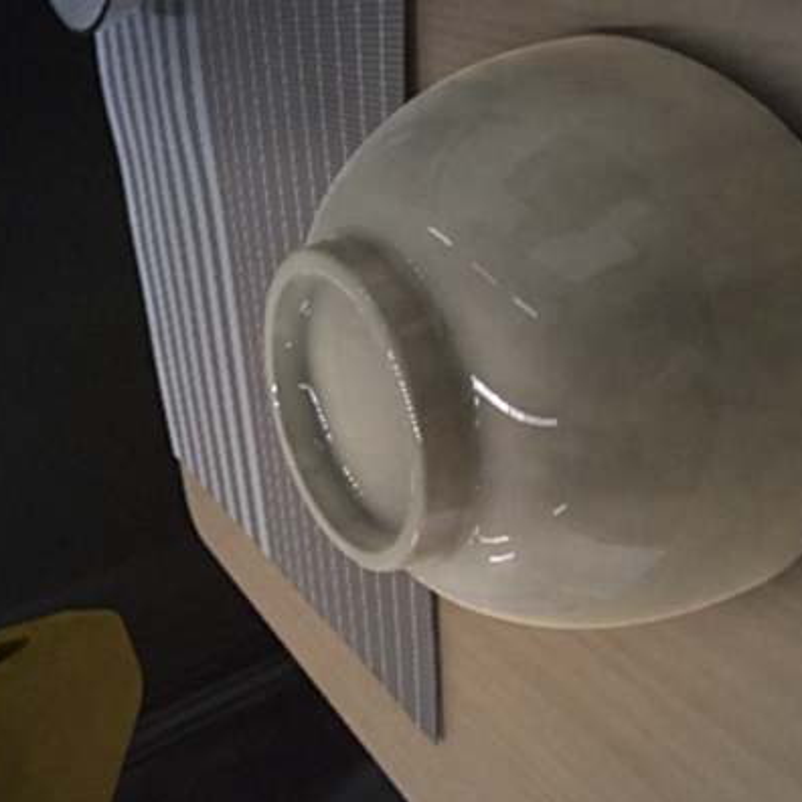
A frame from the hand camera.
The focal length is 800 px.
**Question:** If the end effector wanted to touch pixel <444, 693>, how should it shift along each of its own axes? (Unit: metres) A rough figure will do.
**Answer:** Left by 0.02 metres, down by 0.17 metres, forward by 0.13 metres.

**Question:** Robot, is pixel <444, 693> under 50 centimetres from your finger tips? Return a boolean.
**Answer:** True

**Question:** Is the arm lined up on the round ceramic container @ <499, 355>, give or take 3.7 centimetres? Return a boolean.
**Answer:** True

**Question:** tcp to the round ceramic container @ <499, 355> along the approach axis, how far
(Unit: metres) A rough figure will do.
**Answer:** Around 0.03 metres.

